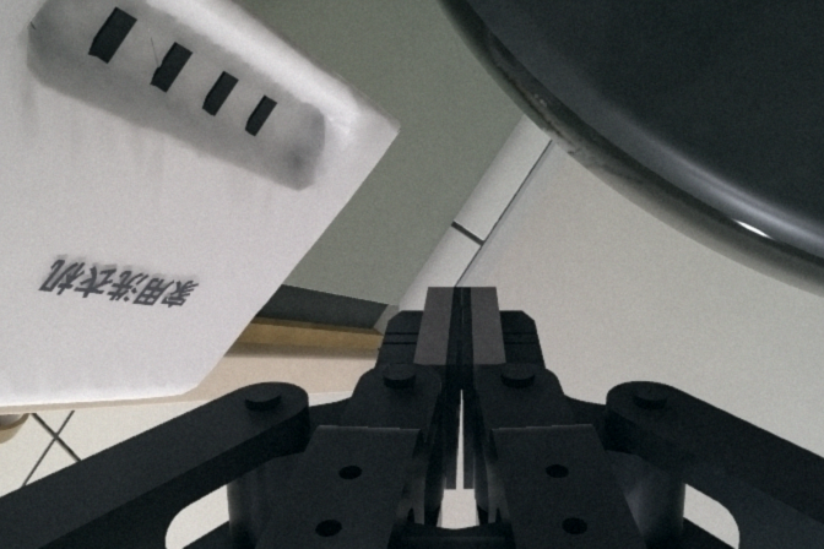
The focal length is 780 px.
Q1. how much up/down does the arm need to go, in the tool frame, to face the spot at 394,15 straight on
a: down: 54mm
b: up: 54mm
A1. b

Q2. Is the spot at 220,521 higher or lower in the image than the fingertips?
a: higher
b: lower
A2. b

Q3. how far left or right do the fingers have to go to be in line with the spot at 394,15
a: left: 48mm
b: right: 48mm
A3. a

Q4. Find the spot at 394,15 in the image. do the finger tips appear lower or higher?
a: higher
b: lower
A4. b

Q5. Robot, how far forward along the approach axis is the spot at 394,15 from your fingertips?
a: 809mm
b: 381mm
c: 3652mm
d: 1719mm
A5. b

